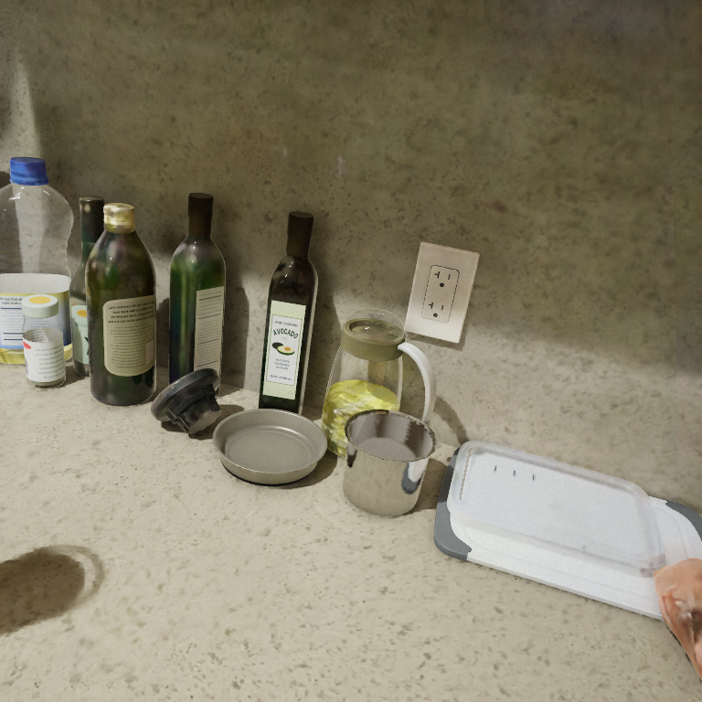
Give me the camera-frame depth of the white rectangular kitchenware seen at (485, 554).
0.630 m

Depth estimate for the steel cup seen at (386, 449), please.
0.737 m

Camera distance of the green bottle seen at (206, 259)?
0.748 m

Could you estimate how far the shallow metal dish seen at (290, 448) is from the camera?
0.756 m

